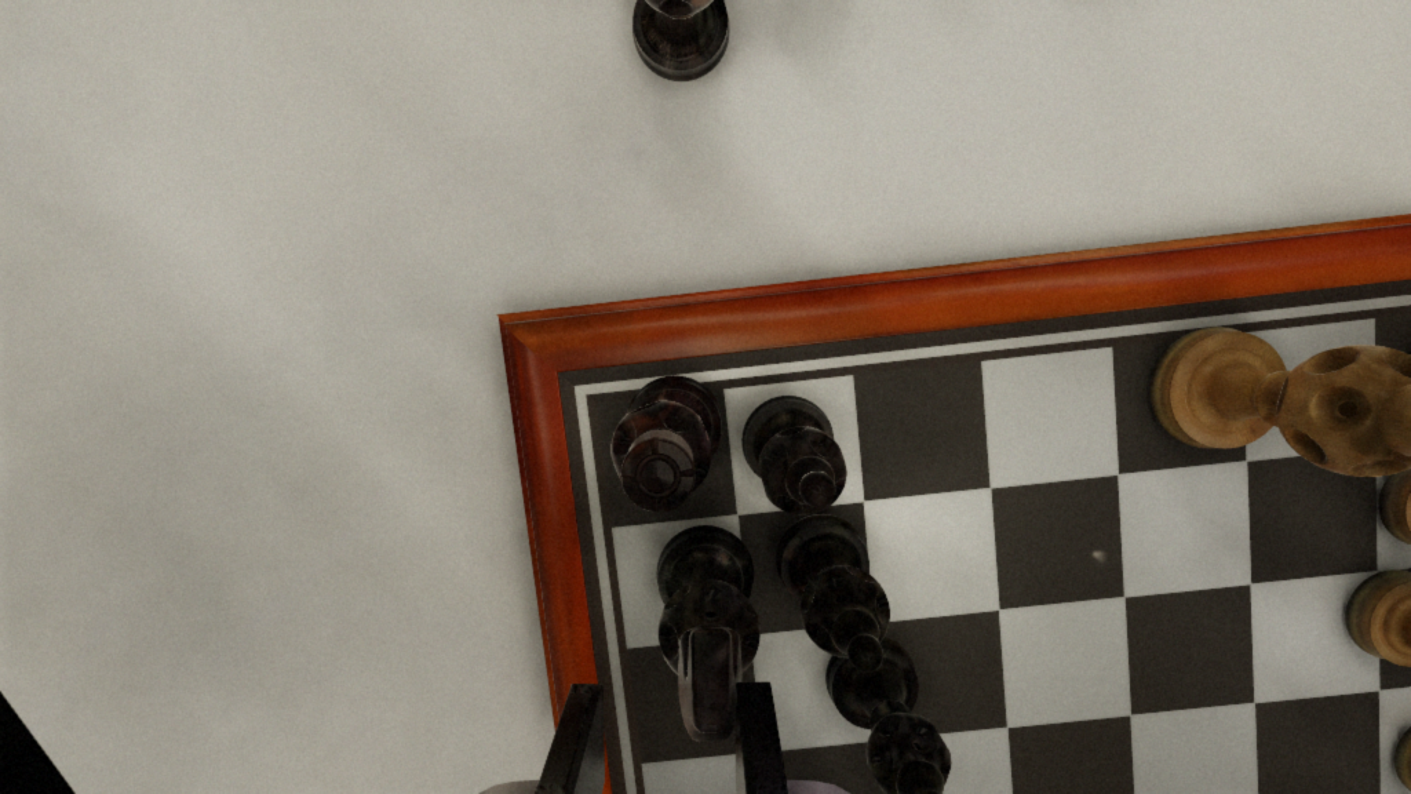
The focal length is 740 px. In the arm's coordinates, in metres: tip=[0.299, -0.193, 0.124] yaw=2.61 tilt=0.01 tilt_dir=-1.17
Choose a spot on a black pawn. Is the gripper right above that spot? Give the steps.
Black pawn: pixel (850, 614)
Spot straight below the gripper: (678, 673)
Offset right in the picture ≈ 0.041 m
Offset up in the picture ≈ 0.016 m
Picture right, in the arm's axes = (cos(yaw), sin(yaw)) = (cos(2.61), sin(2.61)) = (-0.862, 0.507)
Picture up, in the arm's axes = (-sin(yaw), cos(yaw)) = (-0.507, -0.862)
Move = offset right × picture right + offset up × picture up = 0.041 × (-0.862, 0.507) + 0.016 × (-0.507, -0.862) = (-0.043, 0.007) m
Goal = tip + move = (0.299, -0.193) + (-0.043, 0.007) = (0.256, -0.186) m
Distance to move = √((-0.043)² + 0.007²) = 0.044 m
Lined up (within 0.02 m)? 0.044 ≥ 0.02, so no
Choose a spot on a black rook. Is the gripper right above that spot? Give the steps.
Black rook: pixel (677, 429)
Spot straight below the gripper: (678, 673)
Offset right in the picture ≈ 0.001 m
Offset up in the picture ≈ 0.058 m
Picture right, in the arm's axes = (cos(yaw), sin(yaw)) = (cos(2.61), sin(2.61)) = (-0.862, 0.507)
Picture up, in the arm's axes = (-sin(yaw), cos(yaw)) = (-0.507, -0.862)
Move = offset right × picture right + offset up × picture up = 0.001 × (-0.862, 0.507) + 0.058 × (-0.507, -0.862) = (-0.030, -0.049) m
Goal = tip + move = (0.299, -0.193) + (-0.030, -0.049) = (0.269, -0.242) m
Distance to move = √((-0.030)² + (-0.049)²) = 0.057 m
Lined up (within 0.02 m)? 0.057 ≥ 0.02, so no
